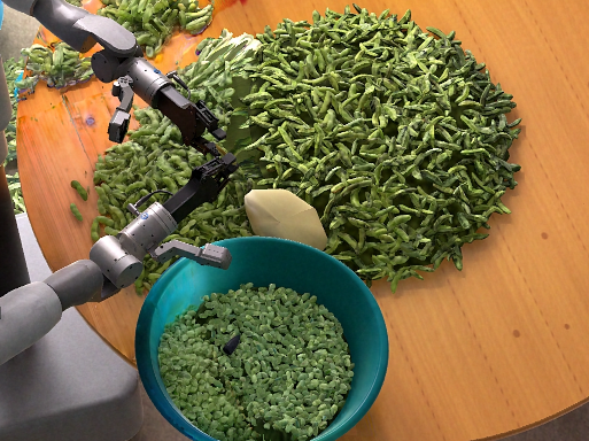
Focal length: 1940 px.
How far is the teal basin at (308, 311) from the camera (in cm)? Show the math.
Real size: about 41.8 cm
Edges: (134, 347), (389, 347)
Apparent size = 389 - 134 = 255 px
Distance from the camera = focal length * real size / apparent size = 1940 * 41.8 / 255 = 318.0 cm
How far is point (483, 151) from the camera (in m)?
3.494
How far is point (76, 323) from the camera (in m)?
3.916
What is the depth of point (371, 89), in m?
3.514
